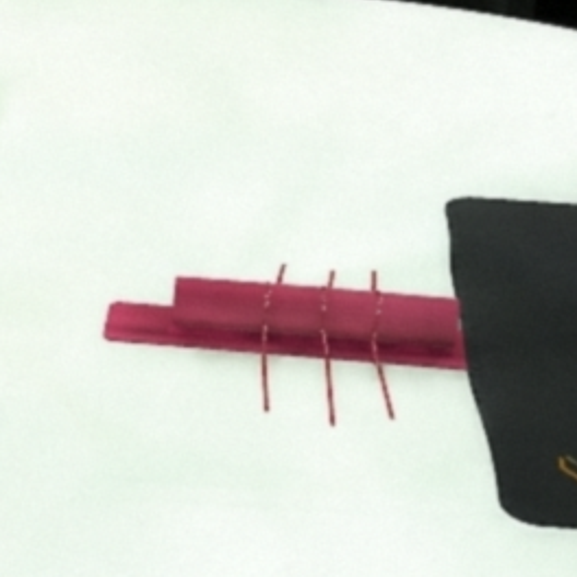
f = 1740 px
<question>Find the depth of the pink cylinder at (291, 328). Write numbers in words.</question>
<answer>nine hundred twenty-nine millimetres</answer>
<question>Report the depth value at the spot at pixel (326, 73). Write numbers in words.</question>
<answer>one thousand three hundred twenty-eight millimetres</answer>
<question>Of the spot at pixel (407, 53) and the spot at pixel (204, 545), which is a longer way from the camera?</question>
<answer>the spot at pixel (407, 53)</answer>
<question>Which is at less depth: the spot at pixel (272, 182) or the spot at pixel (525, 484)?</question>
<answer>the spot at pixel (525, 484)</answer>
<question>Which one is less deep in the scene, the spot at pixel (420, 77) or the spot at pixel (510, 479)?</question>
<answer>the spot at pixel (510, 479)</answer>
<question>Compute the norm of the vector from the spot at pixel (420, 77) to the pink cylinder at (291, 328). Write numbers in words.</question>
<answer>four hundred fifty-two millimetres</answer>
